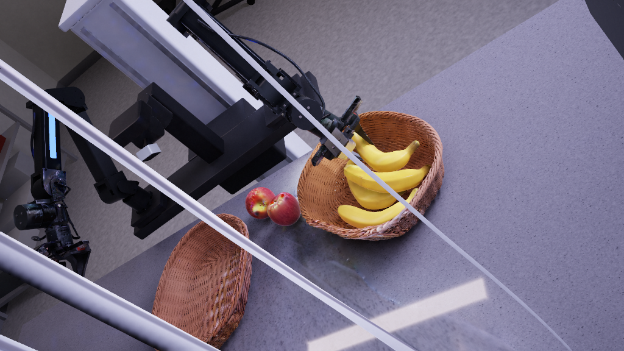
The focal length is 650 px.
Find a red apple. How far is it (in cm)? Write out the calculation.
Location: (289, 208)
Edges: (273, 198), (296, 221)
Apparent size = √((296 − 273)² + (221 − 198)²) = 33 px
True size ≈ 7.8 cm
Distance from the camera = focal length × true size / apparent size = 650 × 7.8 / 33 = 153.6 cm
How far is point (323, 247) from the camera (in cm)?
140.0
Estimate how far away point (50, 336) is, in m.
1.931
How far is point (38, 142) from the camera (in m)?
1.613
